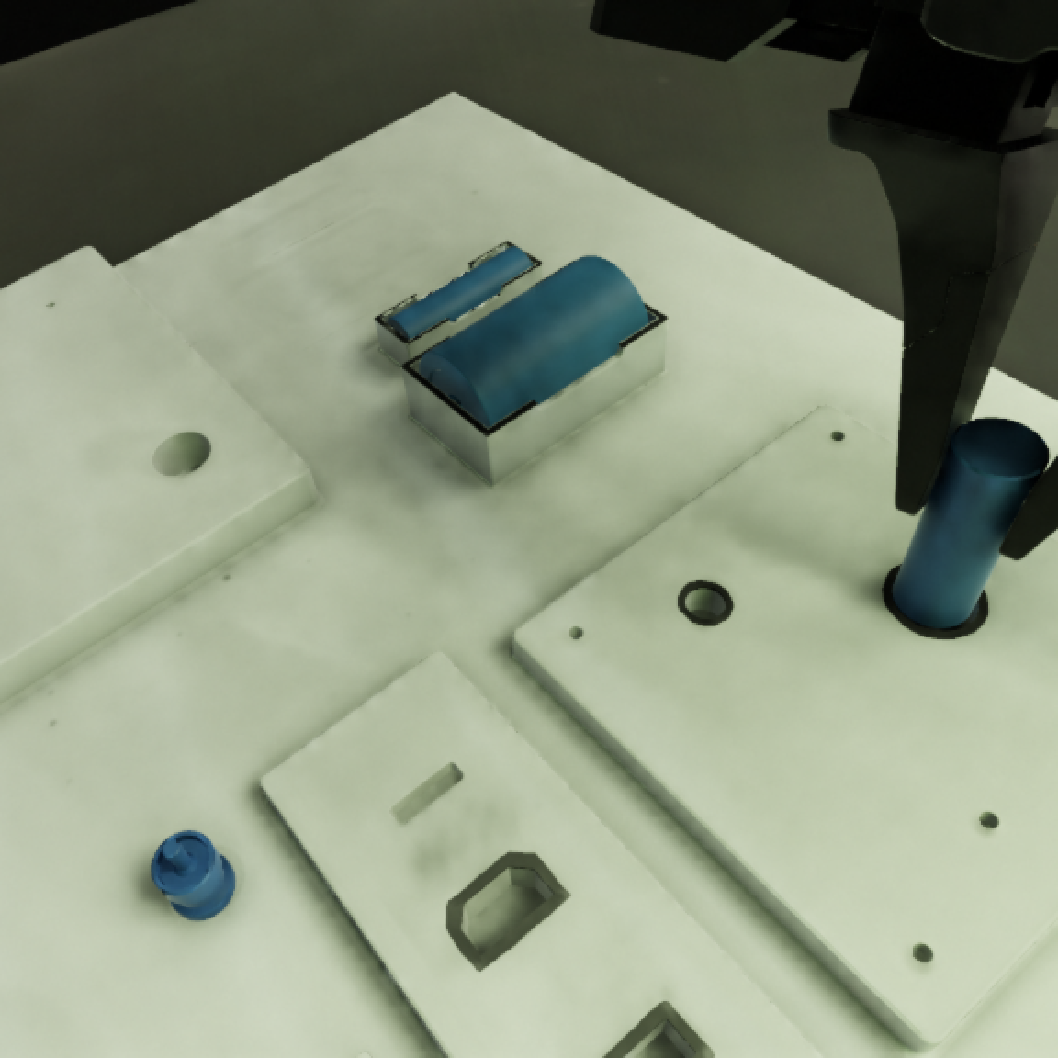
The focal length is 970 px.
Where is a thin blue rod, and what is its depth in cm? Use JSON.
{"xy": [489, 278], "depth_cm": 30.4}
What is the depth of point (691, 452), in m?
0.265
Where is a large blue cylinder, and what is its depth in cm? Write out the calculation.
Position in the image: (487, 379)
Opposite edges: (450, 398), (633, 285)
Apparent size = √((633 − 450)² + (398 − 285)²) = 215 px
Actual size ≈ 5.9 cm
Distance from the camera = focal length × actual size / apparent size = 970 × 5.9 / 215 = 26.6 cm
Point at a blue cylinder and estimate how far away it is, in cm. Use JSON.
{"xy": [963, 487], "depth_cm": 18.3}
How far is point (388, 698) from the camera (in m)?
0.221
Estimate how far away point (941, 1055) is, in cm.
17.1
